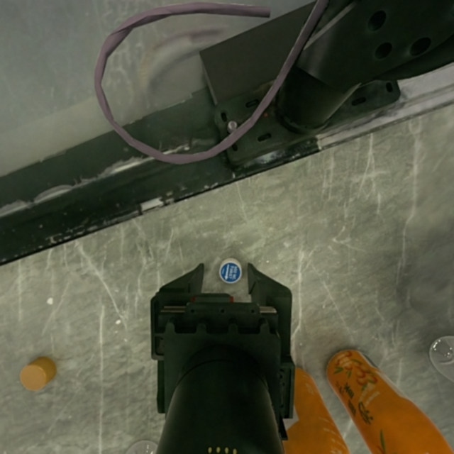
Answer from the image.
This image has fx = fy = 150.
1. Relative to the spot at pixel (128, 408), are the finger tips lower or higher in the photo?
The finger tips are higher in the photo.
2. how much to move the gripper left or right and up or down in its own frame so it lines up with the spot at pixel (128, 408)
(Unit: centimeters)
It's 14.7 cm left and 21.4 cm down in the gripper's frame.
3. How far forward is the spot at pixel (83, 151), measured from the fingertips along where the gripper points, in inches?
Something like 0.7 in.
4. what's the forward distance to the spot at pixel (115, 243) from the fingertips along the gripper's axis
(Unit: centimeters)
That'd be 1.7 cm.
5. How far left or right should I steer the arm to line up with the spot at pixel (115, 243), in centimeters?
Best guess: 15.7 cm left.
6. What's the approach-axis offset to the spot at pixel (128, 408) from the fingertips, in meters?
Approx. 0.016 m.
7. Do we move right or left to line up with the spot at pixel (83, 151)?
Looks like left.
